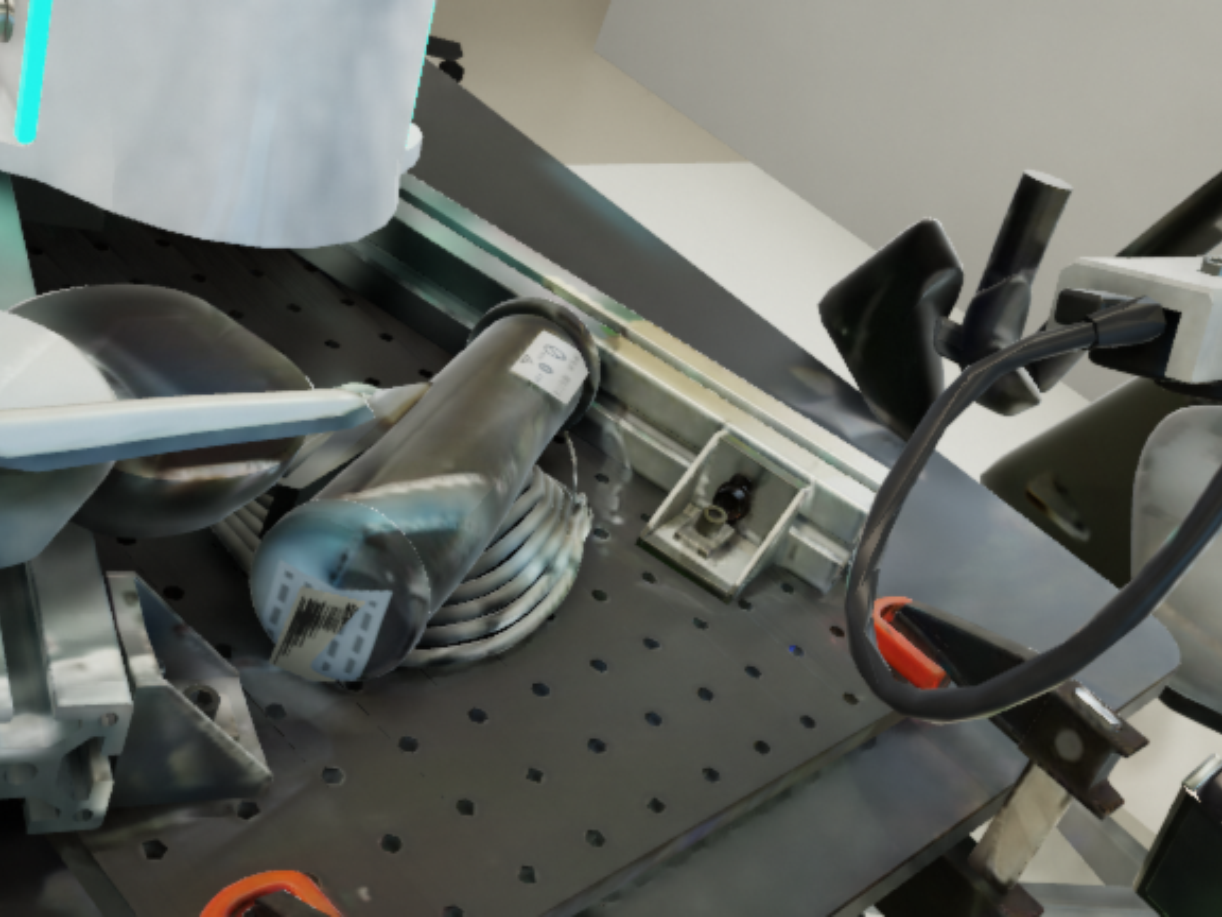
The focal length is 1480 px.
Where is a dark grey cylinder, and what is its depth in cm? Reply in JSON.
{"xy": [340, 582], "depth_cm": 38.8}
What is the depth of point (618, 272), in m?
0.734
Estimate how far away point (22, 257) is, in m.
0.442
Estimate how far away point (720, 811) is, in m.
0.426
